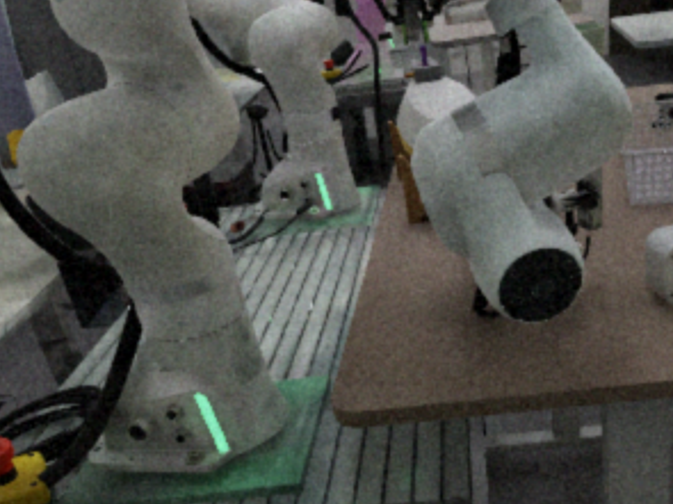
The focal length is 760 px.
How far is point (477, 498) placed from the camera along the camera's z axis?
5.158 feet

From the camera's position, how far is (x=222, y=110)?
2.709 ft

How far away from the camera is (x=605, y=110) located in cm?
56.1

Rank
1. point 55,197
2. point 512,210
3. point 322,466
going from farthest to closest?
point 322,466, point 55,197, point 512,210

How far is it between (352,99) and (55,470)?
2.294m

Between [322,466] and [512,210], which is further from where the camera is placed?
[322,466]

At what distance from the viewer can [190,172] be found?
31.19 inches

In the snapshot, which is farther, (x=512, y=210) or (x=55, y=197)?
(x=55, y=197)

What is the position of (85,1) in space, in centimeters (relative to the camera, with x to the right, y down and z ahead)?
(-20.2, -20.4, 69.8)

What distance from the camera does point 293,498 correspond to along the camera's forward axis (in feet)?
2.617

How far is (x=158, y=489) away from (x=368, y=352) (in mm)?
280

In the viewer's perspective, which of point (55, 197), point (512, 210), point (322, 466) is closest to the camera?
point (512, 210)

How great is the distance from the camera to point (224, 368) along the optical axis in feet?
2.731

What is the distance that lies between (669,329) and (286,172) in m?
1.026

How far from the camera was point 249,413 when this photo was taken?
0.853 meters

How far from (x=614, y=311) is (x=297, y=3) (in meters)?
1.026

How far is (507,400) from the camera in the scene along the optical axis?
2.112 ft

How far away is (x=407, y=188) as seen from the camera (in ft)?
3.515

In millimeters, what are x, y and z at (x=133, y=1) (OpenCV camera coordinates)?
(-165, -207, 702)

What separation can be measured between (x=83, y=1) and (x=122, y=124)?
101 millimetres

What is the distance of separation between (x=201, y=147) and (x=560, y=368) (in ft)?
1.345

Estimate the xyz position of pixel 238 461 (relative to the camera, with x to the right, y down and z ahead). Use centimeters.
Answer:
(-10.7, 23.4, 85.6)
